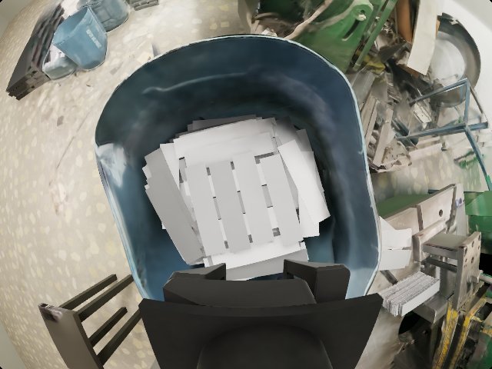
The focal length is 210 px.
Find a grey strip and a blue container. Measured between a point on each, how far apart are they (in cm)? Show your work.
Grey strip: pixel (207, 236), depth ≈ 33.8 cm
Blue container: pixel (74, 43), depth ≈ 88.0 cm
Offset across the image ≈ 154.9 cm
Depth offset = 88.0 - 33.8 = 54.2 cm
Total distance = √(offset across the image² + depth offset²) = √(154.9² + 54.2²) = 164.1 cm
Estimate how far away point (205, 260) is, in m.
0.348
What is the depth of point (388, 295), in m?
0.414
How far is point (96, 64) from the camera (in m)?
1.197
